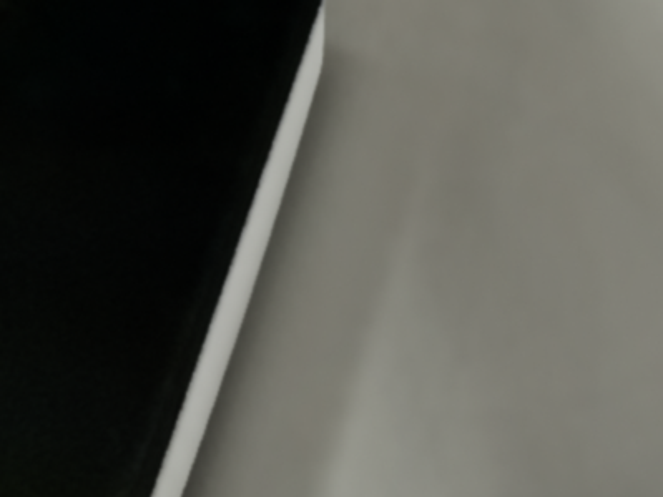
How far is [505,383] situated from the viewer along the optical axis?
27.6 centimetres

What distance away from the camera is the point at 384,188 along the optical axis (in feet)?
0.983

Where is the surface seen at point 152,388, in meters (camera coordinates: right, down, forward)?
(-0.025, 0.019, 0.236)

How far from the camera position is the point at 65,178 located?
0.258m

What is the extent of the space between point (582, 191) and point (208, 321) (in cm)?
8.2

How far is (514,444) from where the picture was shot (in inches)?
10.59

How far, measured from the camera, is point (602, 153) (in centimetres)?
30.6

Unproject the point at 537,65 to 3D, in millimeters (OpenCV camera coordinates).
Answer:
(39, -34, 319)

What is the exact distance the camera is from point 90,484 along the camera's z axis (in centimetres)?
22.7

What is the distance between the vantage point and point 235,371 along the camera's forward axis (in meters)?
0.276

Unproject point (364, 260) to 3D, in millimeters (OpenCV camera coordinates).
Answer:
(6, 2, 290)

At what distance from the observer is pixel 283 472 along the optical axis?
0.868 ft

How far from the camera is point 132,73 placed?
0.271 meters
